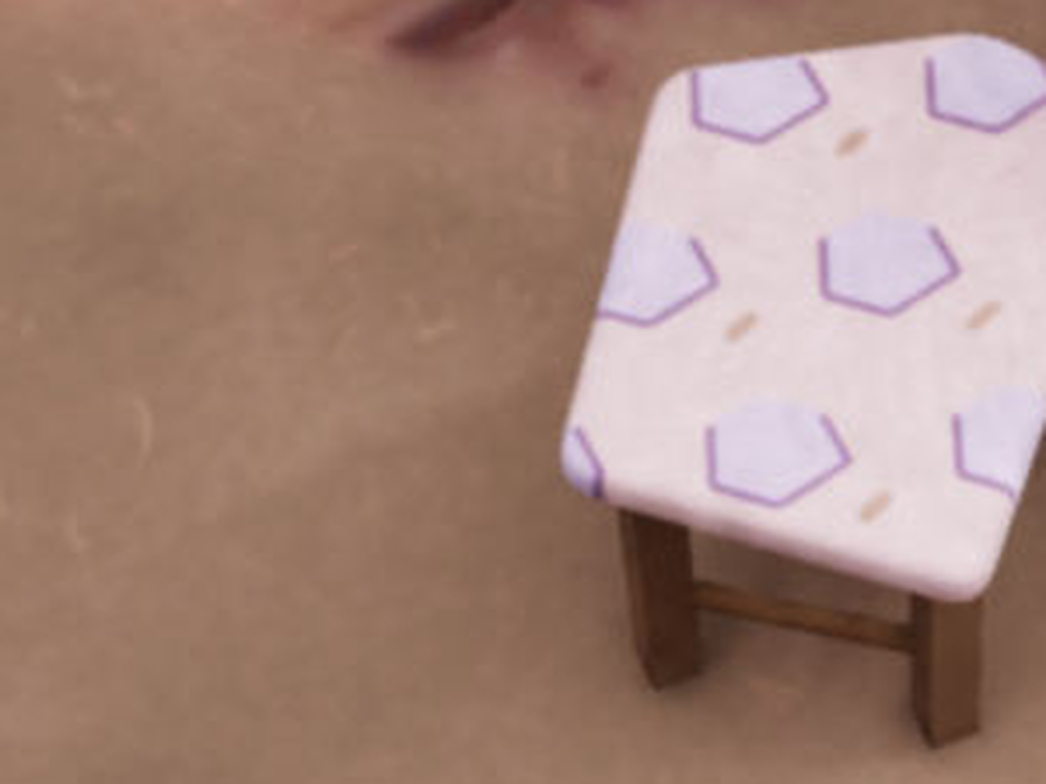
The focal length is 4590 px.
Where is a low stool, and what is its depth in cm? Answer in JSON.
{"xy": [942, 264], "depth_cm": 223.9}
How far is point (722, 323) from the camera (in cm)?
221.8
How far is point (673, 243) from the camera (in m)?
2.240
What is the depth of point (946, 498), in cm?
217.3
